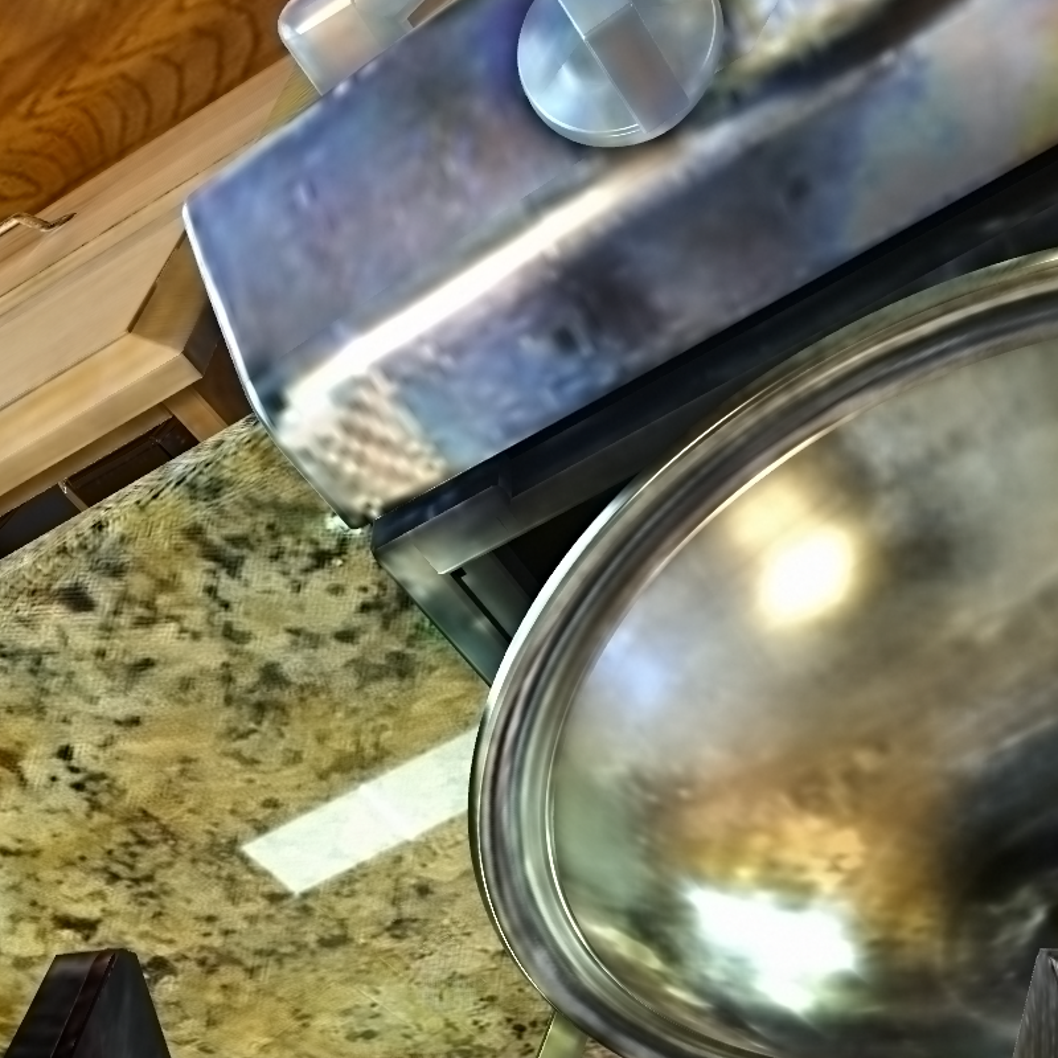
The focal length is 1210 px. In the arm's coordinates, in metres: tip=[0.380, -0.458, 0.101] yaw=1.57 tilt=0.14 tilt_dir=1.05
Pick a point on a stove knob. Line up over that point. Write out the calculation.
Stove knob: at (627, 21)
Where the gripper would land: (530, 226)
Offset right in the picture ≈ 0.022 m
Offset up in the picture ≈ 0.049 m
Picture right, in the arm's axes = (cos(yaw), sin(yaw)) = (cos(1.57), sin(1.57)) = (0.001, 1.000)
Picture up, in the arm's axes = (-sin(yaw), cos(yaw)) = (-1.000, 0.001)
Move = offset right · picture right + offset up · picture up = 0.022 · (0.001, 1.000) + 0.049 · (-1.000, 0.001) = (-0.049, 0.022) m
Goal = tip + move = (0.380, -0.458) + (-0.049, 0.022) = (0.331, -0.436) m
Distance to move = √((-0.049)² + 0.022²) = 0.054 m
Lined up to begin with (within 0.02 m)? 0.054 ≥ 0.02, so no
